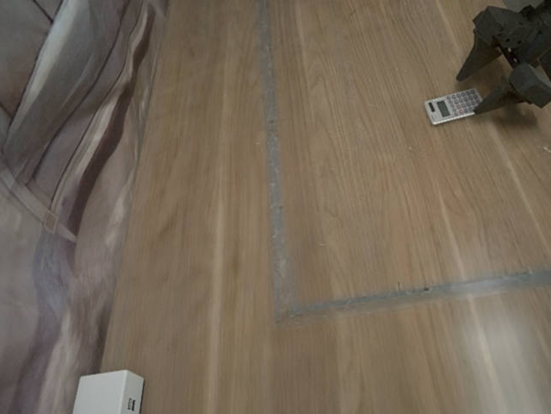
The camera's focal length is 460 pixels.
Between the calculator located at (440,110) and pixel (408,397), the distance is 45 centimetres.
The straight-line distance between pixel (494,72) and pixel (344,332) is 51 centimetres.
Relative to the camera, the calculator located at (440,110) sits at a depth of 74 centimetres.
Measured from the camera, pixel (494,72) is 76 centimetres away.
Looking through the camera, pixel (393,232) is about 65 centimetres away.
